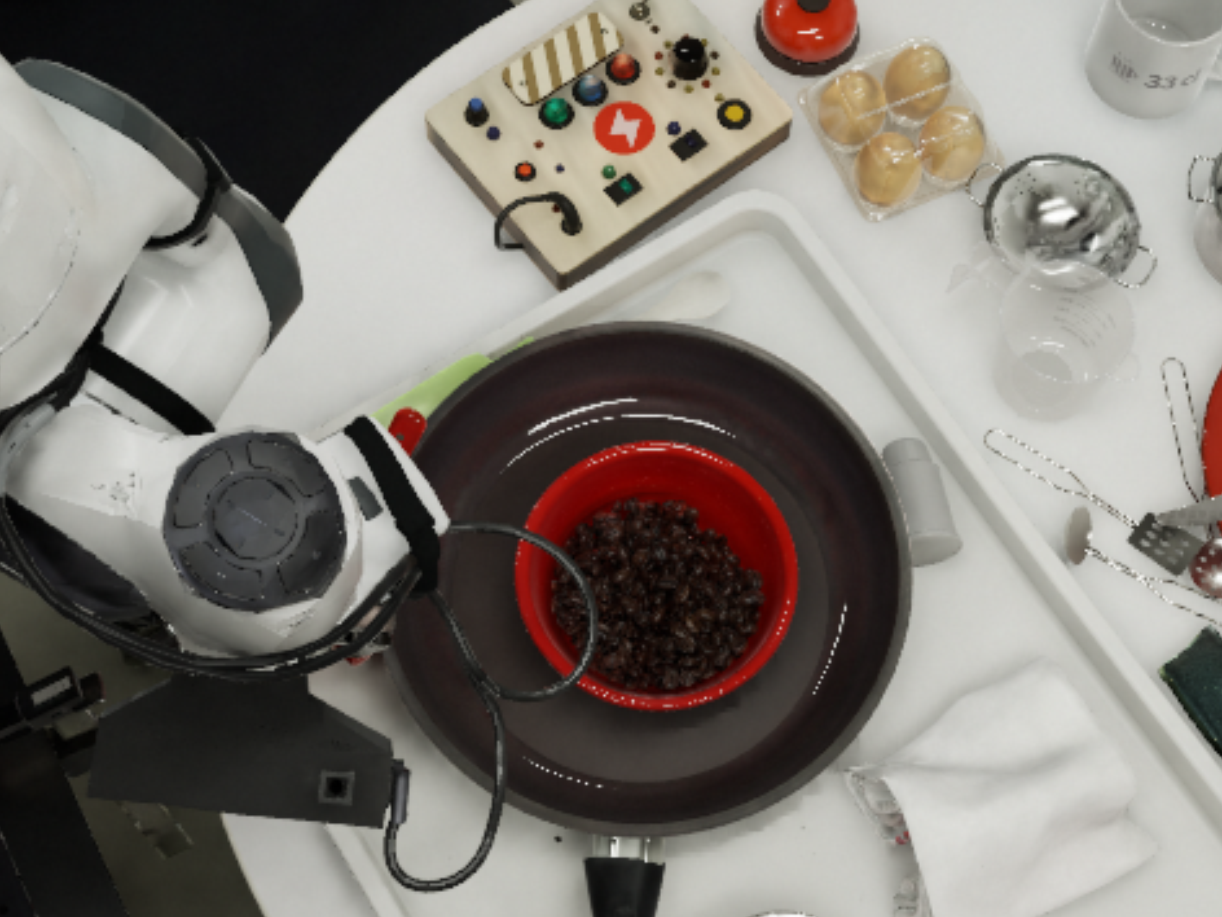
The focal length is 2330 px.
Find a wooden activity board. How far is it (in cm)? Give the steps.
Position in the image: (658, 112)
Edge pixels: (486, 207), (727, 41)
Size in pixels = √((727 − 486)² + (207 − 41)²) = 293 px
True size ≈ 19.8 cm
Depth = focal length × true size ÷ size in pixels = 2330 × 19.8 ÷ 293 = 157.5 cm
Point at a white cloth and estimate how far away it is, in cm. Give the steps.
Position in the image: (1057, 830)
Edge pixels: (938, 717), (1050, 909)
Size in pixels = √((1050 − 938)² + (909 − 717)²) = 222 px
True size ≈ 12.3 cm
Depth = focal length × true size ÷ size in pixels = 2330 × 12.3 ÷ 222 = 129.1 cm
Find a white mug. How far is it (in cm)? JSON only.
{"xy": [1153, 45], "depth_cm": 149.2}
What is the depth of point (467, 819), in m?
1.332
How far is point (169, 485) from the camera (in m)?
0.882
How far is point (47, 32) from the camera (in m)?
1.874
